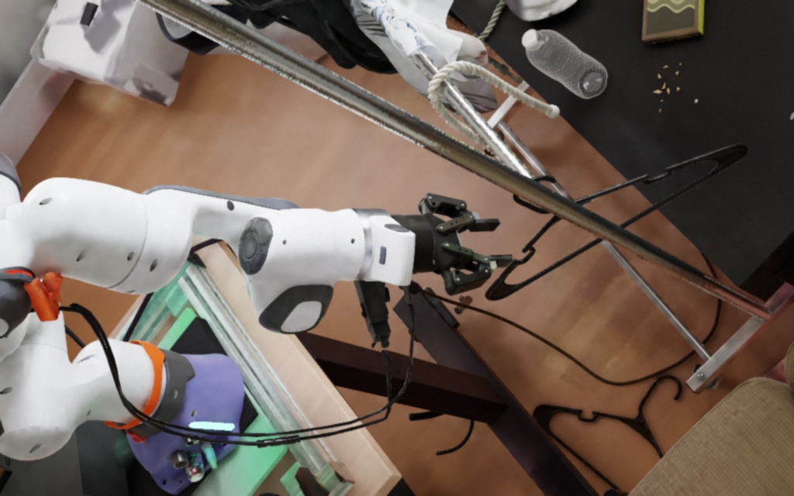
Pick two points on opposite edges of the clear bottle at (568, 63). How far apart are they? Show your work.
Actual size ≈ 5.7 cm
Edges: (557, 80), (579, 48)
Apparent size = √((579 − 557)² + (80 − 48)²) = 39 px
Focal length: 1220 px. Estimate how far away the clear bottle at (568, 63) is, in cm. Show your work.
Depth = focal length × actual size / apparent size = 1220 × 5.7 / 39 = 178.3 cm
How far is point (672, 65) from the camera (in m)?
1.858
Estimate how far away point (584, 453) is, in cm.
230.3
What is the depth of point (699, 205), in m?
1.776
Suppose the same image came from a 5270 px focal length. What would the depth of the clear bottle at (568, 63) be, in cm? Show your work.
Depth = focal length × actual size / apparent size = 5270 × 5.7 / 39 = 770.2 cm
